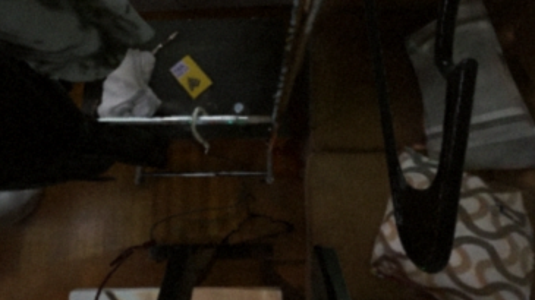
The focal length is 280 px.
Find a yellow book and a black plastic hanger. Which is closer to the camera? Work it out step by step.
Yellow book: pixel (186, 68), depth: about 120.6 cm
Black plastic hanger: pixel (433, 204), depth: about 12.9 cm
Depths: 12.9 < 120.6
Closer to the camera: black plastic hanger
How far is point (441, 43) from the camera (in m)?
0.12
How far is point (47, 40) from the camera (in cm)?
22.1
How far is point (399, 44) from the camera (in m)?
1.21
